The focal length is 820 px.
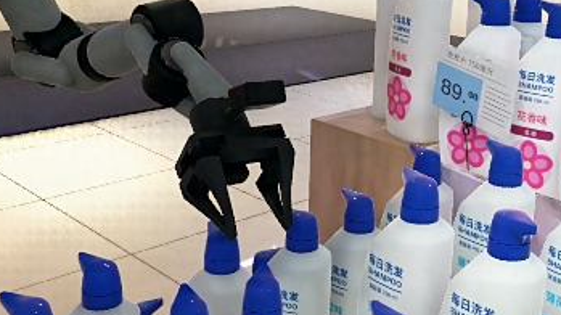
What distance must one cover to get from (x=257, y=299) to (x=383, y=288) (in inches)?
4.83

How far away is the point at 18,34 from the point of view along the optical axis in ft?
3.57

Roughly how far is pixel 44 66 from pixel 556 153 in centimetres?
63.8

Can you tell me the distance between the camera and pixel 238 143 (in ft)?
2.66

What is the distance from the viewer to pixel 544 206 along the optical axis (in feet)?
2.94

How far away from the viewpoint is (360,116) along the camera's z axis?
119.2cm

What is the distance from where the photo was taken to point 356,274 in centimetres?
92.6

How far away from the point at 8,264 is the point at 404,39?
1857mm

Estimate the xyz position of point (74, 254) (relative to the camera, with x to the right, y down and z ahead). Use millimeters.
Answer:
(-627, 296, 2624)

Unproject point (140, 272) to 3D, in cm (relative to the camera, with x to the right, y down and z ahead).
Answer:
(-40.9, 33.8, 250.8)

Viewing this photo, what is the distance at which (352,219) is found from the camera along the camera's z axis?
3.032 ft

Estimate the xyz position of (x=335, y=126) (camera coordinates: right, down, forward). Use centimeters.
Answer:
(7.7, -4.4, 114.2)

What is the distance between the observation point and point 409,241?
2.410ft

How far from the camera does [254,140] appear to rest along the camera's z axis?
82.3cm

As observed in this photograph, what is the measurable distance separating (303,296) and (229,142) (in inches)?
7.57

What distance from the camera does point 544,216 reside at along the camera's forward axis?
900mm
